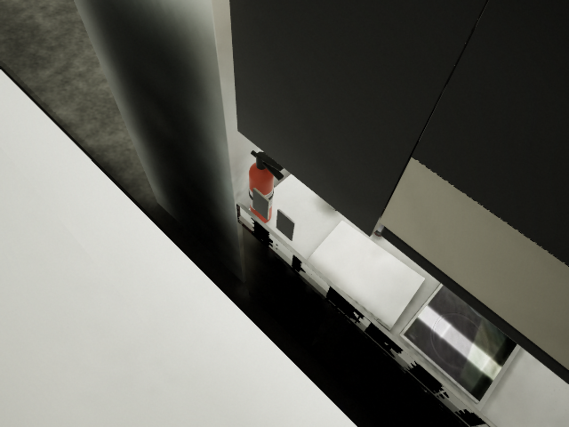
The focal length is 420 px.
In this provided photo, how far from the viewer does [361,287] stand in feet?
4.64

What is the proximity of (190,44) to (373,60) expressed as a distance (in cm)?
60.8

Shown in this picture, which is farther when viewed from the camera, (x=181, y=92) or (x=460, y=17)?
(x=181, y=92)

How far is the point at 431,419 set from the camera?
1.64 metres

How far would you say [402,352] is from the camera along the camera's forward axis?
4.224 feet

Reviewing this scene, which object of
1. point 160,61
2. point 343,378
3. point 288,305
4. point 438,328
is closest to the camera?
point 160,61

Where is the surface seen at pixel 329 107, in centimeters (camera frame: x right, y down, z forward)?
(8.4, -19.9, 78.3)

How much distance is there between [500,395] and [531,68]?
1.14m

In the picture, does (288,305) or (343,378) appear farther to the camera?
(343,378)

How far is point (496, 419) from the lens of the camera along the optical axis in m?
1.25

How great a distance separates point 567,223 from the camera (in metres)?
0.58

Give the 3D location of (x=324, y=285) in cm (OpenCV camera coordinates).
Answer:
(13.5, 23.9, 139.3)

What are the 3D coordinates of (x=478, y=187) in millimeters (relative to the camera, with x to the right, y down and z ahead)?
(301, -41, 647)

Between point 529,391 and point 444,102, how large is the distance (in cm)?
112.5

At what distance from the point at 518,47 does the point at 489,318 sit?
0.55 m

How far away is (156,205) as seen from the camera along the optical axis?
256.8 centimetres

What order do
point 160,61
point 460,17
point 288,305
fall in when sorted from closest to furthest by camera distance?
1. point 460,17
2. point 160,61
3. point 288,305

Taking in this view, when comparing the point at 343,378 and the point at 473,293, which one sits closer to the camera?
the point at 473,293

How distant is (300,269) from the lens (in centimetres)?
142.7

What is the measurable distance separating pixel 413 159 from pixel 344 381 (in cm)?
157.7

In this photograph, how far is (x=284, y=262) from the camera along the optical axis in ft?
4.92

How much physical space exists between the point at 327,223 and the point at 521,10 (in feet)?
3.74

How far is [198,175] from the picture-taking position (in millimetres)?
1695
